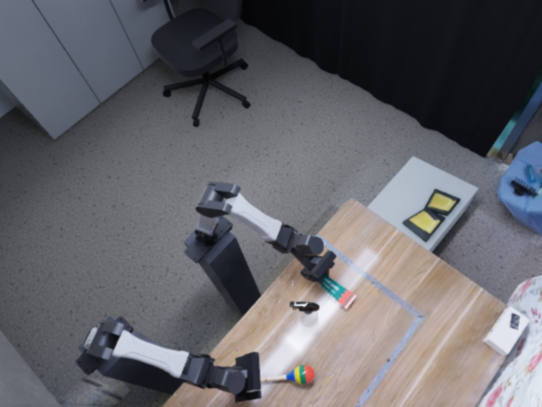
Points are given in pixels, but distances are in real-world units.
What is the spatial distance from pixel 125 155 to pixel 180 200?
1.789ft

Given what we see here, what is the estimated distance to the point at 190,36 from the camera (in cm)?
277.8

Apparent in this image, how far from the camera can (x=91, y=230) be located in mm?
2757

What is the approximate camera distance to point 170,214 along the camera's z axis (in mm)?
2753

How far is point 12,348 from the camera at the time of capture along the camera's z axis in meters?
2.429

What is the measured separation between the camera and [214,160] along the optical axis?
9.537ft

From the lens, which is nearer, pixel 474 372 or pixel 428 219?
pixel 474 372

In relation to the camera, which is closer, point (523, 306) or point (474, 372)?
point (474, 372)

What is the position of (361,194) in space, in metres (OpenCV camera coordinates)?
(0.553, -0.055, 2.680)

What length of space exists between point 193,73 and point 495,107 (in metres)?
1.734

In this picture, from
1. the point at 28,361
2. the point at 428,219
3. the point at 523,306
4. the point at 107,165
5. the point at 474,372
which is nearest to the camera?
the point at 474,372

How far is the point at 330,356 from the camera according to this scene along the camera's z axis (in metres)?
1.435

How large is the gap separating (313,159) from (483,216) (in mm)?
1080

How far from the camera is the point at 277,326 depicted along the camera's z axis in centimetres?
149.9

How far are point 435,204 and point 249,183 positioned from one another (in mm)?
1134

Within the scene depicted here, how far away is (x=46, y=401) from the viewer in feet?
7.257

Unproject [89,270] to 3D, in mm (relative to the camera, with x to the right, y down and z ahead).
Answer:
(-1058, 388, 2633)

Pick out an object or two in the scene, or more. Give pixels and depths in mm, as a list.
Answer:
- white box [500, 341]: 1355 mm
- multicoloured maraca [298, 372]: 1373 mm
